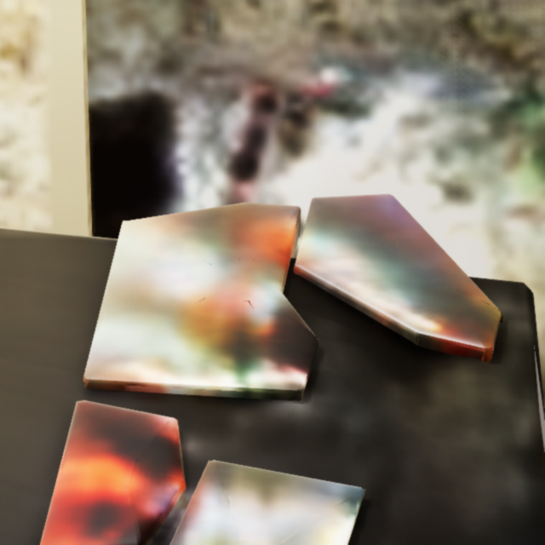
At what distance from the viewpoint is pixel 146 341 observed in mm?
535

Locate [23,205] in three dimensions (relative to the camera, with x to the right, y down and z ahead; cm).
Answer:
(-8.8, -2.4, 76.0)

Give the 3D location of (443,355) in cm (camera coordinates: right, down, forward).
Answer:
(4.3, 2.1, 54.0)

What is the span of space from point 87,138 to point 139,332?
223 millimetres

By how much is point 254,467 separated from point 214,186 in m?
0.29

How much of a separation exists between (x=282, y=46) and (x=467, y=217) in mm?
93

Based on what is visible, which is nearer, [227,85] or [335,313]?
[335,313]

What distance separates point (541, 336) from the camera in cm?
79.1

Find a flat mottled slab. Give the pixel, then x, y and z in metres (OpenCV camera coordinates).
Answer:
(172, 301), at (-0.026, 0.008, 0.553)

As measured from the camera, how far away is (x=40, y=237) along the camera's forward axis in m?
0.59

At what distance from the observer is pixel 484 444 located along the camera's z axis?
504 millimetres

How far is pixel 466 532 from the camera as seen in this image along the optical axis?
47.2 centimetres

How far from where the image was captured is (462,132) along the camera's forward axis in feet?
2.47

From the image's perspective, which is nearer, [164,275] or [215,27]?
[164,275]

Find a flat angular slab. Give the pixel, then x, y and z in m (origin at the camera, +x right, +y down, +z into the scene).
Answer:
(351, 238), at (0.021, -0.009, 0.588)

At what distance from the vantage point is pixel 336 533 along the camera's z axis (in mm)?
465

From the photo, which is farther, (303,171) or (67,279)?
(303,171)

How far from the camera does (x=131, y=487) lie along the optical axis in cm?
47.5

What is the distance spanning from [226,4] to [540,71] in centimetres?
11.0
